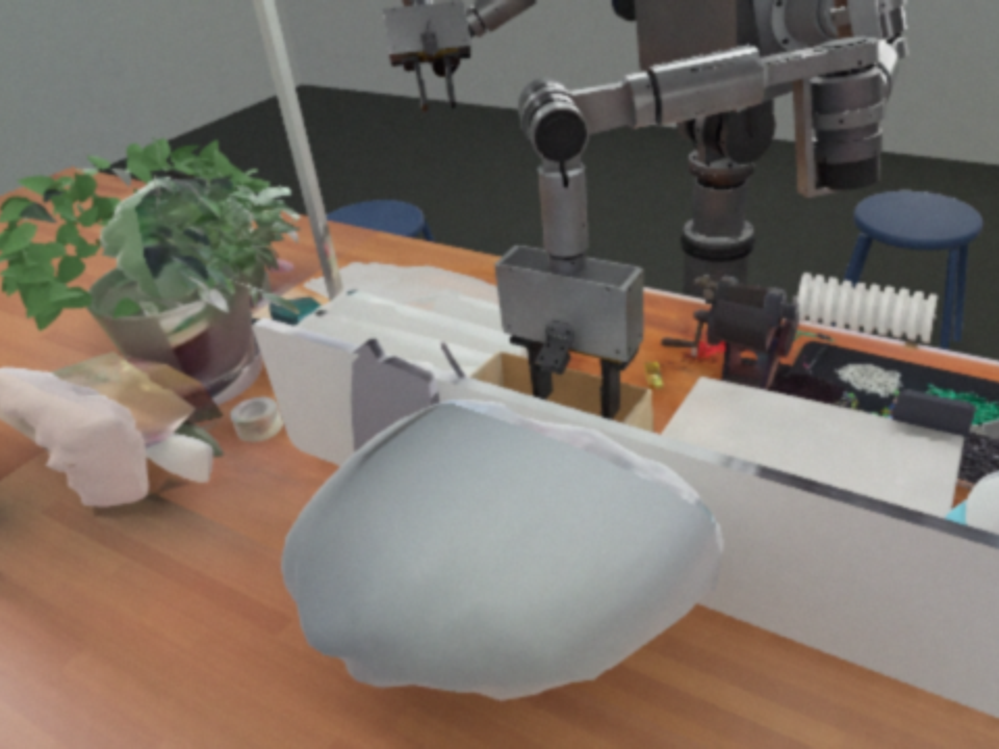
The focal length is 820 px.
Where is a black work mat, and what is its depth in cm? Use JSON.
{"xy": [827, 367], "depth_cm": 119.6}
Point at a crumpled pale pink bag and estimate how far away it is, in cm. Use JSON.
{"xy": [115, 475], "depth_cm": 98.0}
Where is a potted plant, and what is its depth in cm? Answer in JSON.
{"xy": [163, 315], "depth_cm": 109.6}
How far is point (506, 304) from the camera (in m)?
0.84
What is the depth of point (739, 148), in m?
1.46
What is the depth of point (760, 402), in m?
0.96
